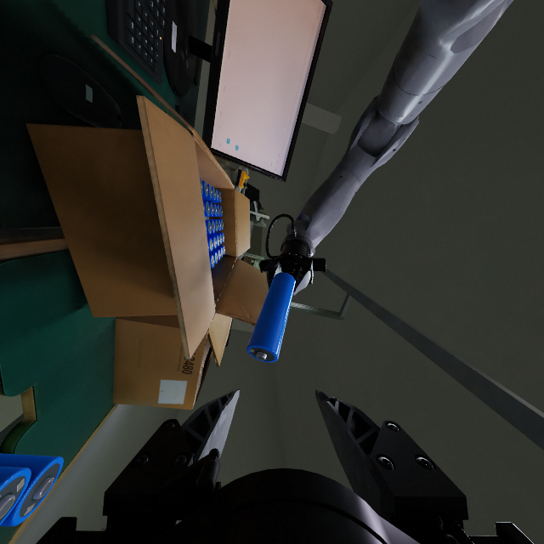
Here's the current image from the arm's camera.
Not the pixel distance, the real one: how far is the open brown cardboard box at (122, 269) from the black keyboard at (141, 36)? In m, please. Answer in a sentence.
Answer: The distance of the open brown cardboard box at (122, 269) from the black keyboard at (141, 36) is about 0.461 meters.
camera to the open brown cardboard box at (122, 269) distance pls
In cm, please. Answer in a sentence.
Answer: The open brown cardboard box at (122, 269) lies at roughly 28.9 centimeters from the camera.
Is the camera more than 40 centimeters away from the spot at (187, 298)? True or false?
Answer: False.
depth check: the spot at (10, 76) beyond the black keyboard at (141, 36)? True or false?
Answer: False.
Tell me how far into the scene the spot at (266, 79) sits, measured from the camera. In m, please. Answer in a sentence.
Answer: In this image, the depth of the spot at (266, 79) is roughly 0.535 meters.
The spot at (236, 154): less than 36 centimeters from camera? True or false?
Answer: False.
